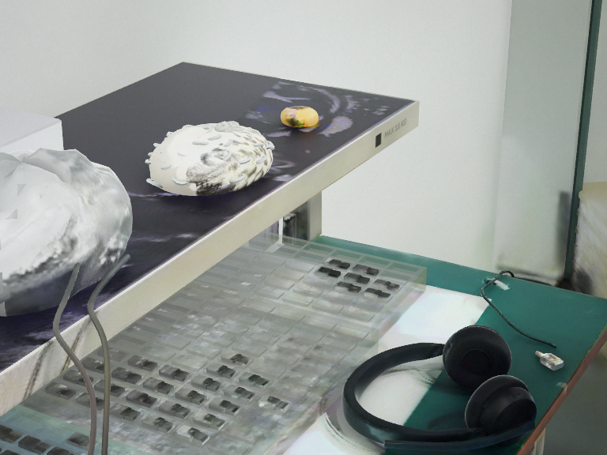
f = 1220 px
The image puts the black headphones near (487, 416) at a depth of 114 cm.
From the viewpoint of this photo, point (533, 15) is 275 cm away.
The real-world distance between point (533, 15) and the black headphones near (487, 416) is approximately 177 cm.
